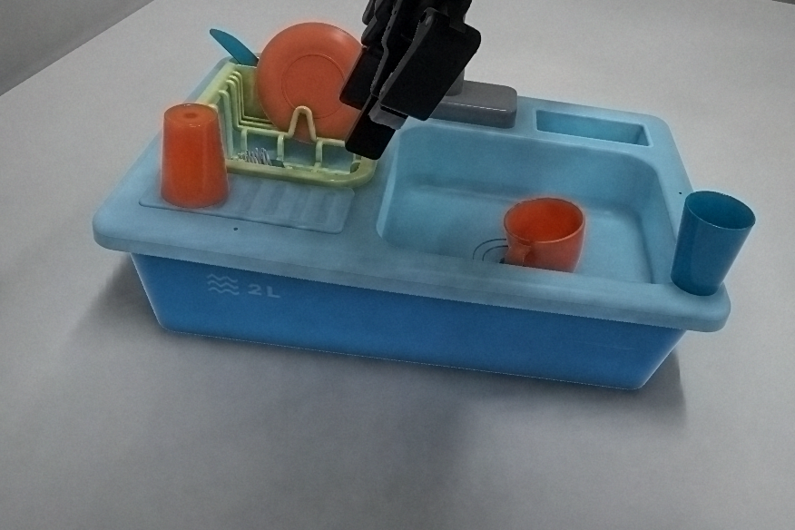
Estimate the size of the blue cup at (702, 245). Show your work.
Real span ~ 6.3 cm
Edges: (681, 289), (728, 195)
Span in pixels = sqrt((728 - 681)**2 + (289 - 195)**2) = 105 px
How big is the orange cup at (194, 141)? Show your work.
Real span ~ 6.3 cm
Edges: (194, 103), (194, 207)
Span in pixels = 207 - 103 = 104 px
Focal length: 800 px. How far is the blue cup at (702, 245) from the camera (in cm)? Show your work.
Distance from the camera = focal length * real span / span in pixels = 800 * 6.3 / 105 = 48.0 cm
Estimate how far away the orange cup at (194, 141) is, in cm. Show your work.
Distance from the camera = focal length * real span / span in pixels = 800 * 6.3 / 104 = 48.5 cm
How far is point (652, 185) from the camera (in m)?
0.616
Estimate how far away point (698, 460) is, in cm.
50.5
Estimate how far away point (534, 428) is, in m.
0.510
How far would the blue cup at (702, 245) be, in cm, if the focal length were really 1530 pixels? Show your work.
Distance from the camera = focal length * real span / span in pixels = 1530 * 6.3 / 105 = 91.8 cm
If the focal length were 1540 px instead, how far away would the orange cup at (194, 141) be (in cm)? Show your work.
Distance from the camera = focal length * real span / span in pixels = 1540 * 6.3 / 104 = 93.3 cm
